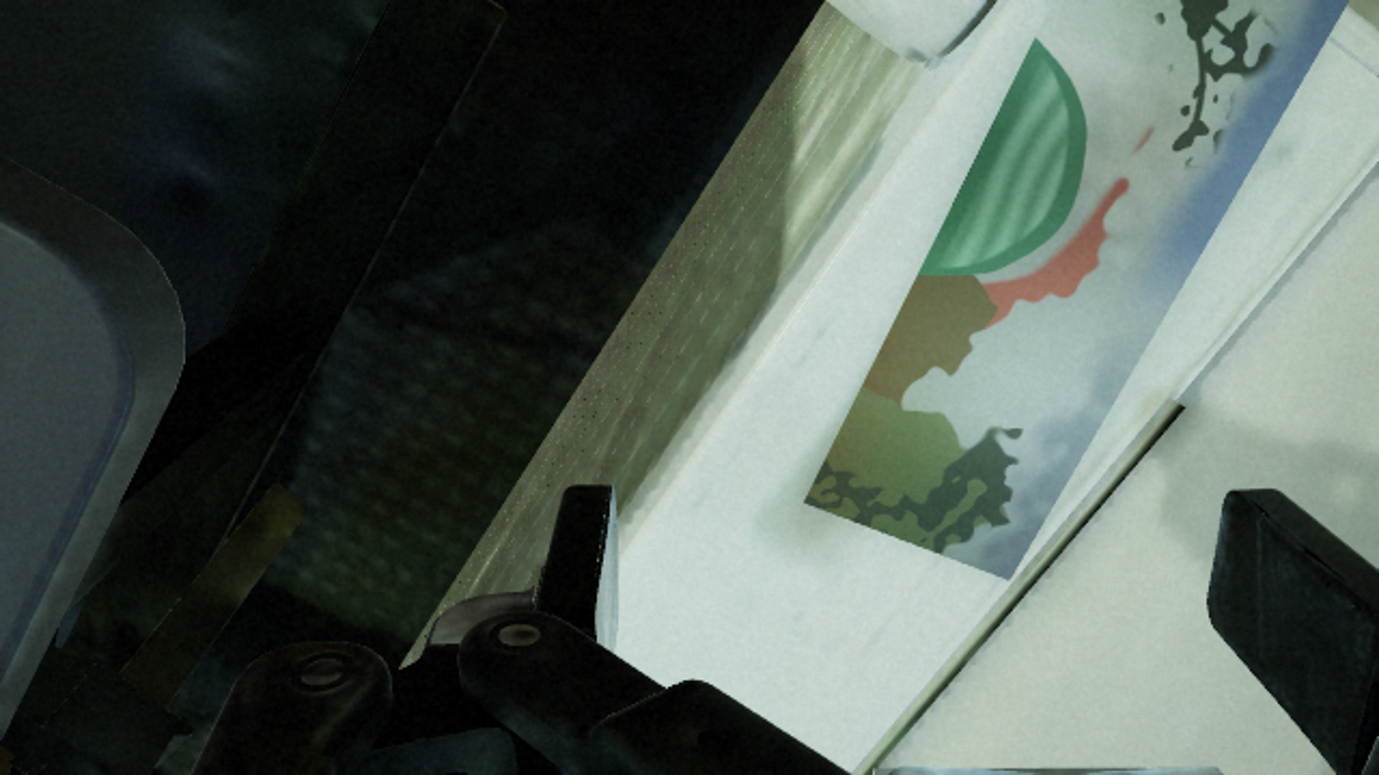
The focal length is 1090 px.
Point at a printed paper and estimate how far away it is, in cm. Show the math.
Pixel: (1067, 274)
Edge pixels: (961, 185), (1169, 306)
Size in pixels = √((1169 - 961)² + (306 - 185)²) = 241 px
Physical size ≈ 7.6 cm
Depth = focal length × physical size / size in pixels = 1090 × 7.6 / 241 = 34.4 cm
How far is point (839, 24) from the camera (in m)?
0.608
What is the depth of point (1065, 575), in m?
0.363
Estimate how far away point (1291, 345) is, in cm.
32.2
